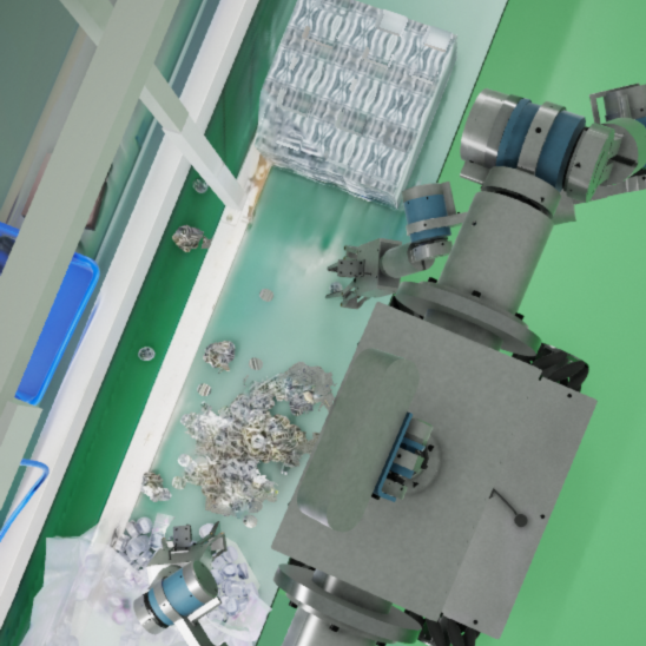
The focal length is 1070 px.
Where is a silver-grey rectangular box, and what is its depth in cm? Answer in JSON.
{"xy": [321, 101], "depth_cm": 183.5}
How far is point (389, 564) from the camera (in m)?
1.048
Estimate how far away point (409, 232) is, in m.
1.526
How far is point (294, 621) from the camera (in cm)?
112.3
